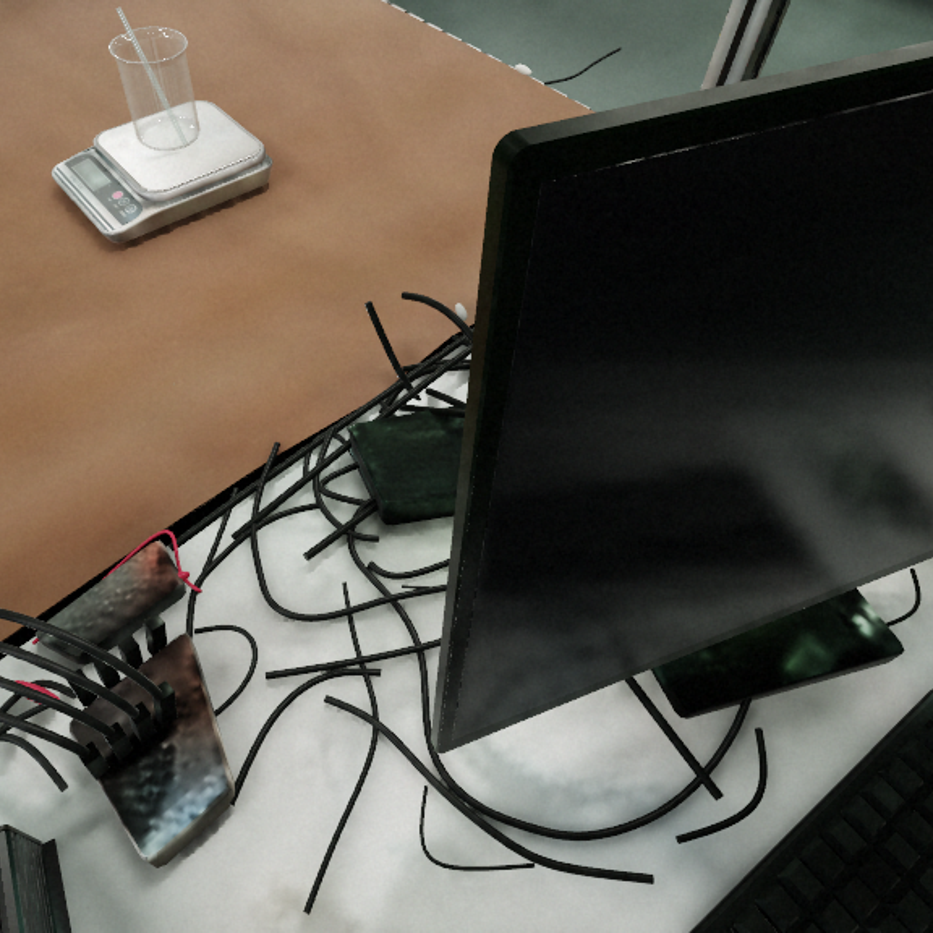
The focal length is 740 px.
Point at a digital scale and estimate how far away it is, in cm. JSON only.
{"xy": [146, 178], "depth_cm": 75.2}
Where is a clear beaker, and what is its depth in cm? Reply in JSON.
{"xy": [167, 115], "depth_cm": 74.8}
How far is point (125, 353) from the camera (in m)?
0.67
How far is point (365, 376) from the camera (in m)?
0.66
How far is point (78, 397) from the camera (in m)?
0.63
